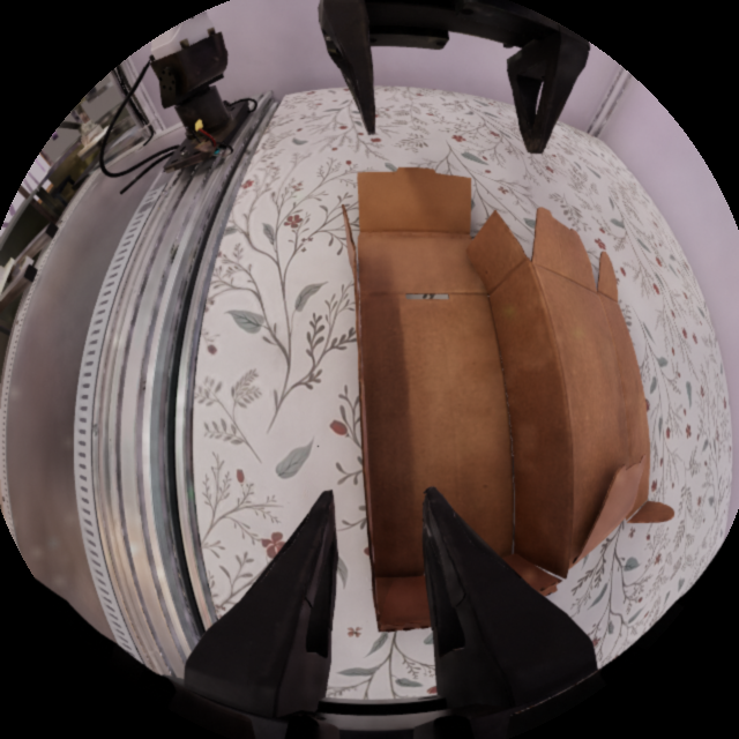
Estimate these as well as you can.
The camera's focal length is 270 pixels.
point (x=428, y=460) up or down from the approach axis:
Down.
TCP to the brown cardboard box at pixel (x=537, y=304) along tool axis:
65 mm.
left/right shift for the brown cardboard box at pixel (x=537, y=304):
Right 86 mm.
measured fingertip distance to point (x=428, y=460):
61 mm.
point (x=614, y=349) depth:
143 mm.
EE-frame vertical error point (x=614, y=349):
Up 36 mm.
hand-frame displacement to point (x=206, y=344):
Left 120 mm / up 27 mm / forward 96 mm.
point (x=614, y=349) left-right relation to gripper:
Right.
